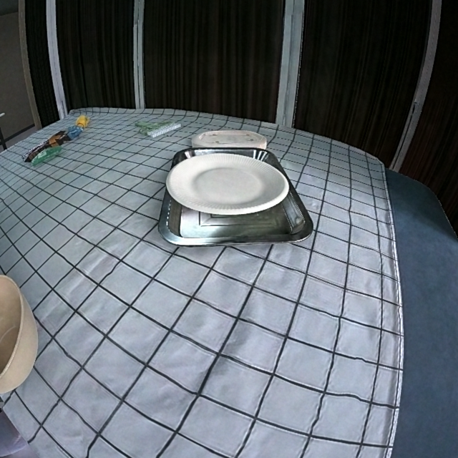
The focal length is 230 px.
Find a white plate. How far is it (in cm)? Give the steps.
Location: (200, 183)
Opposite edges: (166, 183), (288, 183)
Span in pixels = 288 - 166 = 122 px
Actual span ≈ 17.4 cm
Distance from the camera = focal length * actual span / span in pixels = 230 * 17.4 / 122 = 32.8 cm
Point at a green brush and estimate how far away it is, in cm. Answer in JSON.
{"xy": [167, 127], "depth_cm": 54.0}
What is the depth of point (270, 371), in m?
0.159
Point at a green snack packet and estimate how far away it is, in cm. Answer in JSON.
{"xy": [41, 158], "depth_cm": 42.4}
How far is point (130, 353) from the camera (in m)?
0.162
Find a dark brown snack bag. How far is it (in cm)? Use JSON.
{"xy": [59, 141], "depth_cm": 49.2}
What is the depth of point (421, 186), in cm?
42.9
